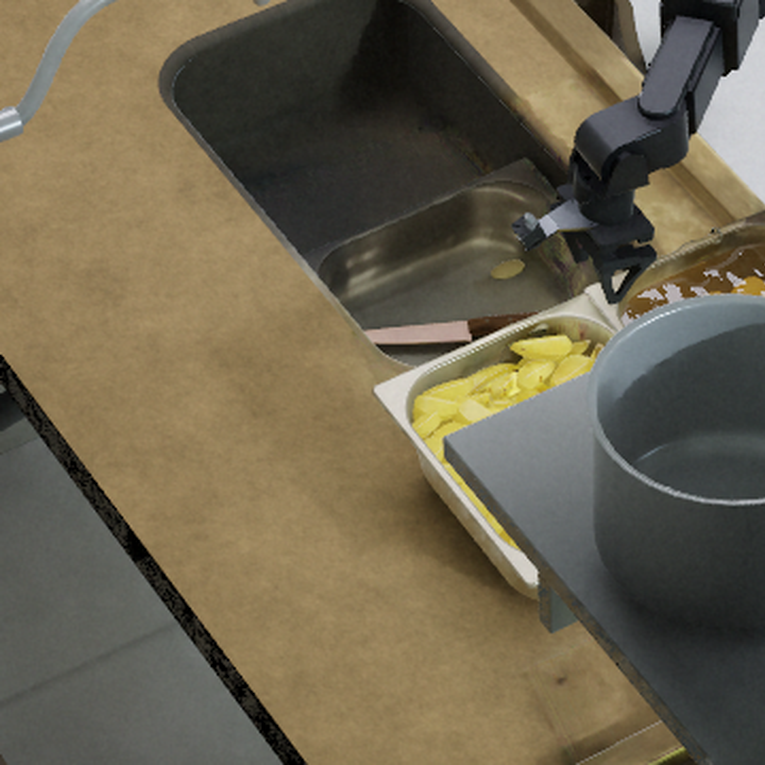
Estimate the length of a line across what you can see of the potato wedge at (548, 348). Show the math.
Physical span ≈ 6.3 cm
Endpoints: (512, 348), (571, 348)
Apparent span = 571 - 512 = 59 px
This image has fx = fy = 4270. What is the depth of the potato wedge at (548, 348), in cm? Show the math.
Distance from the camera = focal length · physical span / apparent span = 4270 · 6.3 / 59 = 455.9 cm
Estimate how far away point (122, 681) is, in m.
5.492
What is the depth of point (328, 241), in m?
5.012
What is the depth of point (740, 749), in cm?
330.2
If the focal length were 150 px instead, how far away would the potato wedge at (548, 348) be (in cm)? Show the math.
Distance from the camera = focal length · physical span / apparent span = 150 · 6.3 / 59 = 16.0 cm
